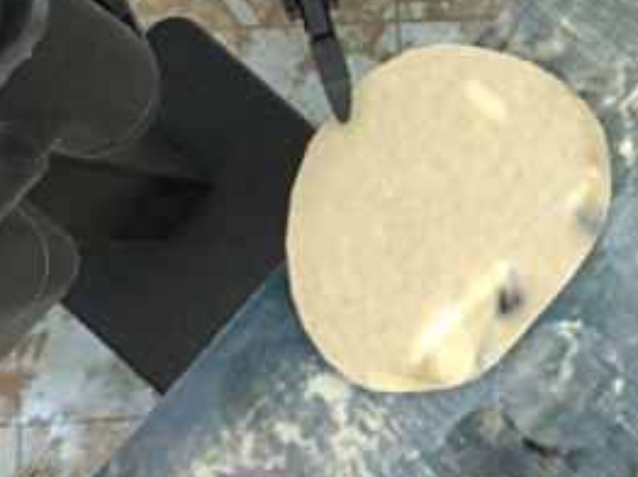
the spot at [295, 402] depth from viewpoint (cm)	78.1
the spot at [502, 429] depth from viewpoint (cm)	75.2
the spot at [605, 229] distance to camera (cm)	73.2
the spot at [385, 156] depth estimate (cm)	74.1
deeper object, the spot at [256, 45] vs the round wooden board at pixel [510, 178]	spot at [256, 45]
depth of the spot at [154, 429] (cm)	80.2
the spot at [595, 205] depth value (cm)	71.1
